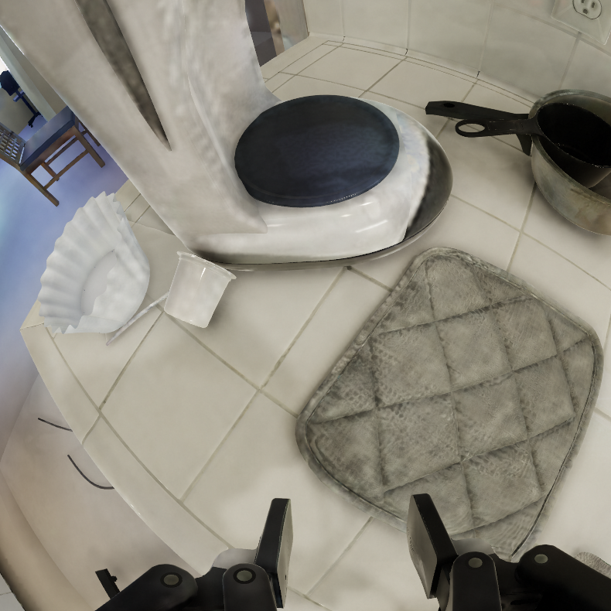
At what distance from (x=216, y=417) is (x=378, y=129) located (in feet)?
0.821

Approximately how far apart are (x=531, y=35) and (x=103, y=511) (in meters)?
1.911

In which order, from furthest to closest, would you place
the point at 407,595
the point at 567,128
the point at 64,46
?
the point at 567,128, the point at 407,595, the point at 64,46

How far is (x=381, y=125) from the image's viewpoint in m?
0.223

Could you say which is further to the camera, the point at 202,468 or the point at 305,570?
the point at 202,468

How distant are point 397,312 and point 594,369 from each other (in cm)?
16.6

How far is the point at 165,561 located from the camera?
3.055 feet

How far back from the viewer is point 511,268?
21.8 cm

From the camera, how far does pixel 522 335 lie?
0.618 ft

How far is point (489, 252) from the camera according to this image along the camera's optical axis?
22.6cm

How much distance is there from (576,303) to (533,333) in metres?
0.064

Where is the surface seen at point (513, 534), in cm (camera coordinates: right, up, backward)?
(13.4, -15.5, -14.2)

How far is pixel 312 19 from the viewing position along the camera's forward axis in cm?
37.9

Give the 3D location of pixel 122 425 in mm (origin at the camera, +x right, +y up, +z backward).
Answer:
(-153, -100, -225)

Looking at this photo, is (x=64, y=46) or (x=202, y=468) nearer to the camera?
(x=64, y=46)

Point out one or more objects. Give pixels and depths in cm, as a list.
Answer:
- white paper coffee filter (92, 271): 28.7 cm
- black scoop (571, 124): 20.6 cm
- gray quilted mat (409, 407): 19.0 cm

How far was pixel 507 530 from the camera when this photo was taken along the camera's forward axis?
14.4cm

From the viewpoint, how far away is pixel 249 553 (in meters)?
0.074
